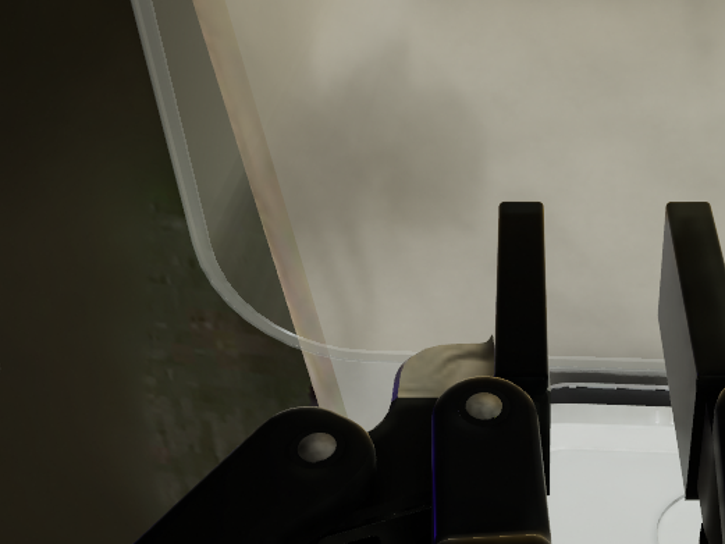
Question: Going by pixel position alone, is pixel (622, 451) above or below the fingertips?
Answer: In the image, pixel (622, 451) is below the fingertips.

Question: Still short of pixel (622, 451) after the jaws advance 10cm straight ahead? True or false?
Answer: True

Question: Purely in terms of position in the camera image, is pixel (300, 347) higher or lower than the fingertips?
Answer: In the camera image, pixel (300, 347) appears lower than the fingertips.

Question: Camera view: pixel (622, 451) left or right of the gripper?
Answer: Looks like right.

